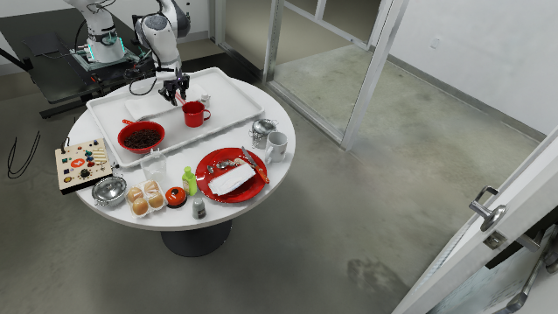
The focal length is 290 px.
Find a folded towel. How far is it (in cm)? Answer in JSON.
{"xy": [232, 182], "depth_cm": 101.9}
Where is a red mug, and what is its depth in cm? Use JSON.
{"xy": [194, 110], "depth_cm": 129.6}
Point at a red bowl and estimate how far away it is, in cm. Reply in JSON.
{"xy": [159, 129], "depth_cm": 116.3}
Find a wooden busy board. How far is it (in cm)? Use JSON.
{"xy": [94, 158], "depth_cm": 103.6}
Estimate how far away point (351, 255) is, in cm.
168.0
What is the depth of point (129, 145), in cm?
109.1
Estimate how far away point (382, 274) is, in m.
1.621
